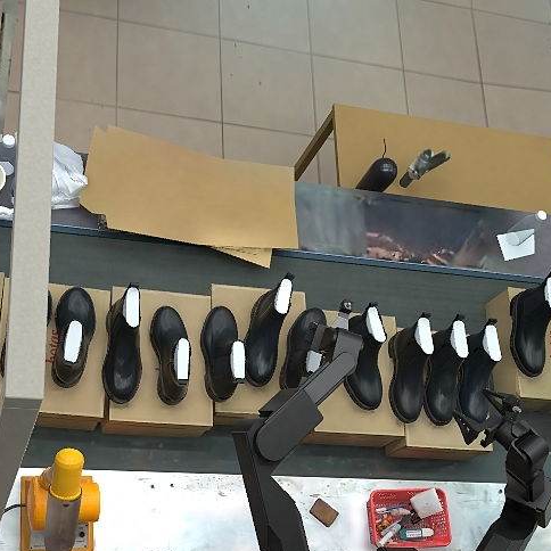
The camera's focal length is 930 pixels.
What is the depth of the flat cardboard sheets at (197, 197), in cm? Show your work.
Actual size ≈ 58.9 cm
Edge pixels: (84, 171), (295, 221)
Size in pixels = √((295 - 84)² + (221 - 171)²) = 217 px
Distance = focal length · actual size / size in pixels = 930 · 58.9 / 217 = 252.4 cm
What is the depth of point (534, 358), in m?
2.573
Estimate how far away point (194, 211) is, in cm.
250.3
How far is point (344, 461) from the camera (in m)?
2.495
